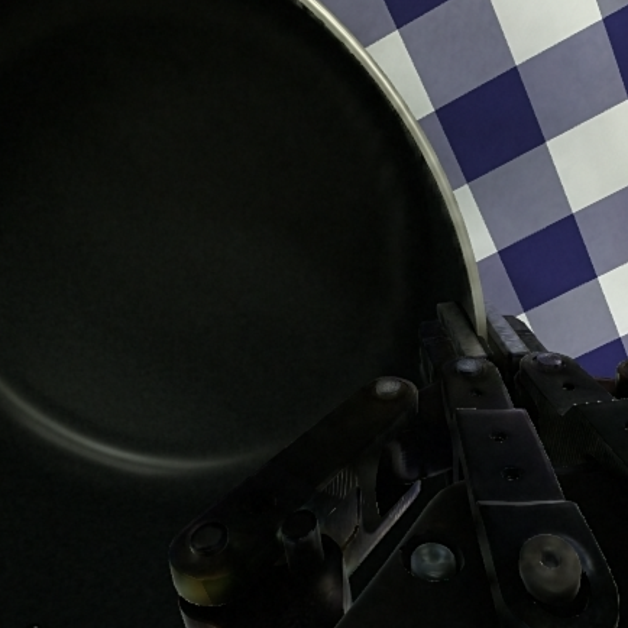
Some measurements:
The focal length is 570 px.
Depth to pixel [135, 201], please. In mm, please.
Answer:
Somewhere near 240mm.
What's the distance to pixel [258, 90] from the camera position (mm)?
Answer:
Its depth is about 217mm.
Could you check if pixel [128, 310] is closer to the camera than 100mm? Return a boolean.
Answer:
false
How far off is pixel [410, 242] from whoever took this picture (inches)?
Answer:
Somewhere near 9.1in.
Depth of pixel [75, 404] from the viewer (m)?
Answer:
It's roughly 0.287m from the lens.
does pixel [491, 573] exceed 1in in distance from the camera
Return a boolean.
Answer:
true
